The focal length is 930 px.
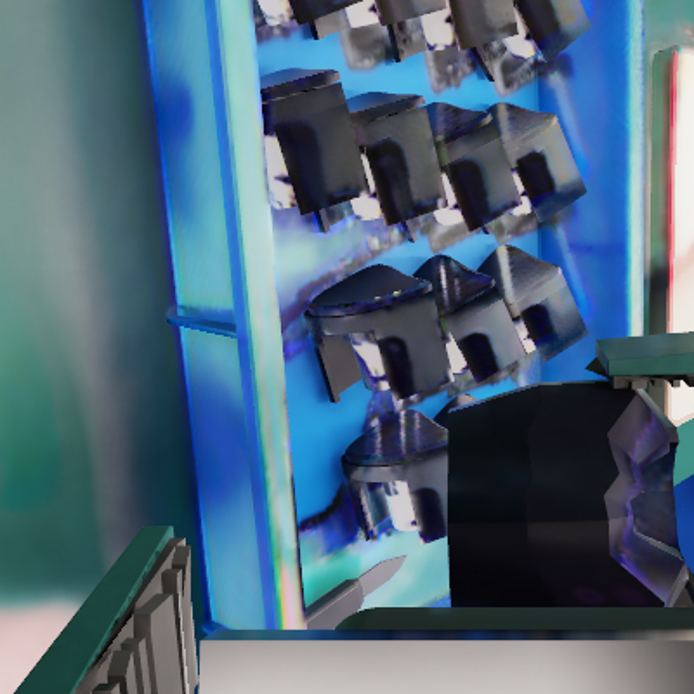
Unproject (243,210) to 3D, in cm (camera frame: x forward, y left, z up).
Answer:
(36.4, 3.9, 5.2)

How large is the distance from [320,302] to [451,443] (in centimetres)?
25.3

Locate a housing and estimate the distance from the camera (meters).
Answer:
(401, 464), 0.483 meters

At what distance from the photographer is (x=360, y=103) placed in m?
0.455

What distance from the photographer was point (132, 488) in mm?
427

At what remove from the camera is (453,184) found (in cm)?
48.3

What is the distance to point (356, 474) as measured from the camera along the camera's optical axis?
49.5cm

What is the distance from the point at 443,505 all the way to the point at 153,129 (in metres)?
0.237

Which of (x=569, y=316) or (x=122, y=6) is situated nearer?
(x=122, y=6)

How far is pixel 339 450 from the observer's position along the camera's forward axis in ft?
1.660

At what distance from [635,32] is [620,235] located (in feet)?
0.394

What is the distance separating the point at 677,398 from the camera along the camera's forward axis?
2.415ft

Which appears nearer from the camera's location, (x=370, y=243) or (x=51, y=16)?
(x=51, y=16)

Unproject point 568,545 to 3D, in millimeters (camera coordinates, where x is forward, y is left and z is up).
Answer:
(178, -43, -39)

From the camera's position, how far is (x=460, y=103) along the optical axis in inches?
21.29

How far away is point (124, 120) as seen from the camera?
40.4 centimetres

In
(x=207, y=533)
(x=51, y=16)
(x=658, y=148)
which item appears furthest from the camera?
(x=658, y=148)

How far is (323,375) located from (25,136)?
0.183 meters
